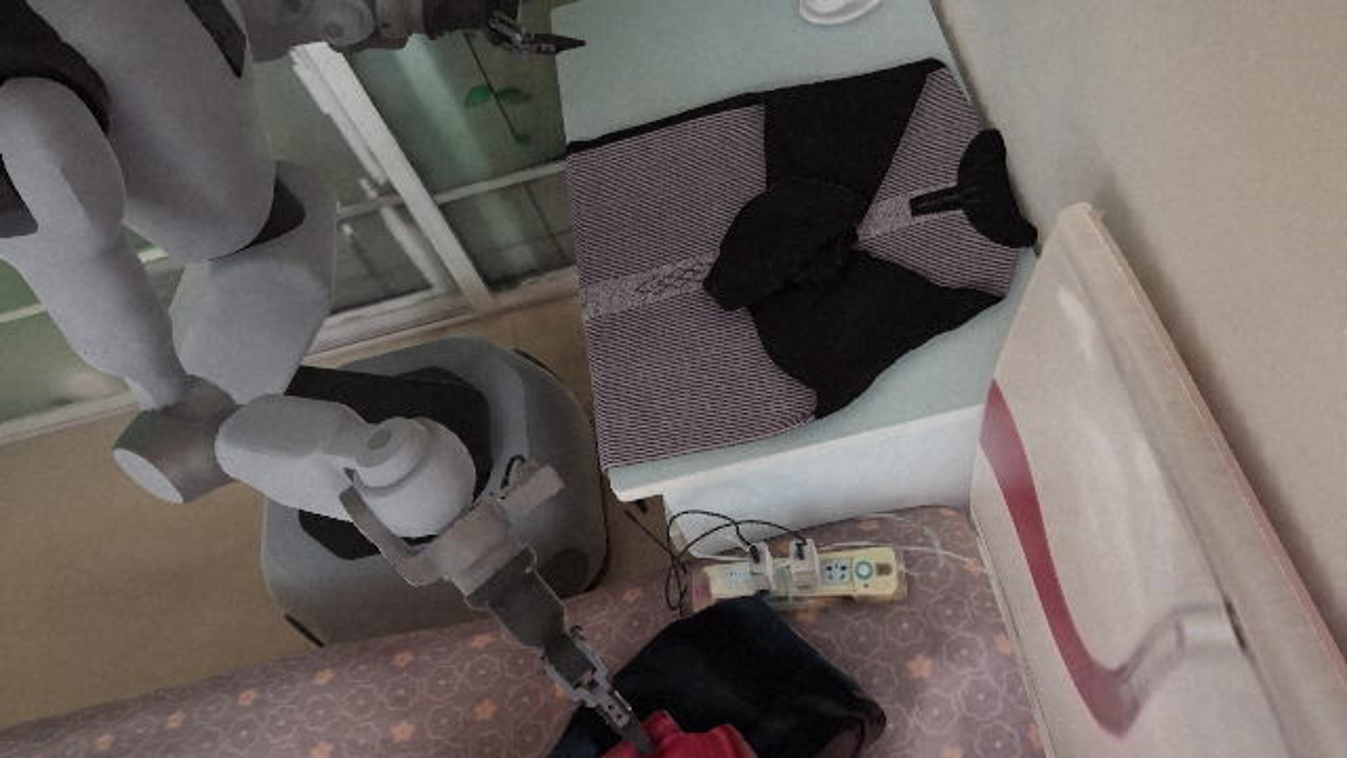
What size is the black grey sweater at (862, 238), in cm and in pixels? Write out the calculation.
Real span: about 50.5 cm
Edge pixels: (583, 310), (1016, 199)
Apparent span = sqrt((1016 - 583)^2 + (310 - 199)^2) = 447 px
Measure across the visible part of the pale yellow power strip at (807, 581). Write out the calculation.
Real span: about 24.0 cm
Edge pixels: (692, 595), (904, 571)
Apparent span = sqrt((904 - 692)^2 + (595 - 571)^2) = 213 px
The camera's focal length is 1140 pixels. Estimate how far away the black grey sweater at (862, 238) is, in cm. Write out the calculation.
Depth = focal length * real span / apparent span = 1140 * 50.5 / 447 = 128.8 cm
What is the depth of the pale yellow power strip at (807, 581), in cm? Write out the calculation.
Depth = focal length * real span / apparent span = 1140 * 24.0 / 213 = 128.5 cm
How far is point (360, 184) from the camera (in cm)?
198.4
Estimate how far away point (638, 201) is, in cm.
139.8
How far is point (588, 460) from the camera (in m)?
1.89
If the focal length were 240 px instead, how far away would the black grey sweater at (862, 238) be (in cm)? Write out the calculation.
Depth = focal length * real span / apparent span = 240 * 50.5 / 447 = 27.1 cm
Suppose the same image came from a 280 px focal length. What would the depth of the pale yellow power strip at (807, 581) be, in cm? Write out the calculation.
Depth = focal length * real span / apparent span = 280 * 24.0 / 213 = 31.5 cm
